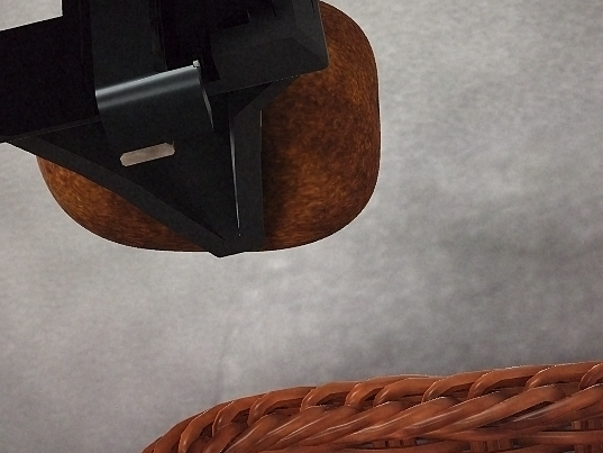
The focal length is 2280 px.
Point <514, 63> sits 64.1 cm from the camera.
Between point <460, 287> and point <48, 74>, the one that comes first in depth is point <48, 74>.
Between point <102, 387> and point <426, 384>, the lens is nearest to point <426, 384>.
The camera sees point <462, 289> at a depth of 57.8 cm.
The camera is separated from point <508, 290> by 57.7 cm.
